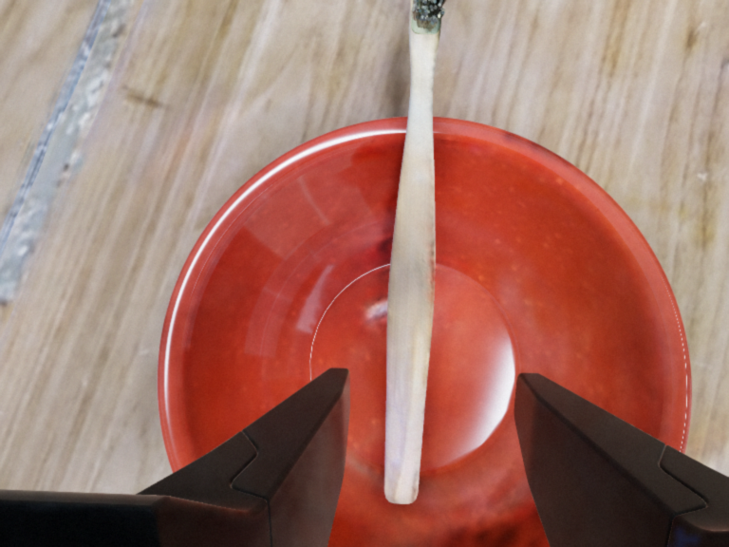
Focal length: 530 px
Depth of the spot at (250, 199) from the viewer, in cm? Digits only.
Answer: 18.0
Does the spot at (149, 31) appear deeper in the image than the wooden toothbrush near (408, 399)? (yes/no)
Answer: Yes
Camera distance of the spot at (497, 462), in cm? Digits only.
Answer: 19.8
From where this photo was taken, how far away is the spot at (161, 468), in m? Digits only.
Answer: 0.221
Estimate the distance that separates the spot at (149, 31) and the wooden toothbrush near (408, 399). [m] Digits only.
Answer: 0.215
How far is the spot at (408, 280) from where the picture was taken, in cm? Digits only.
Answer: 18.0
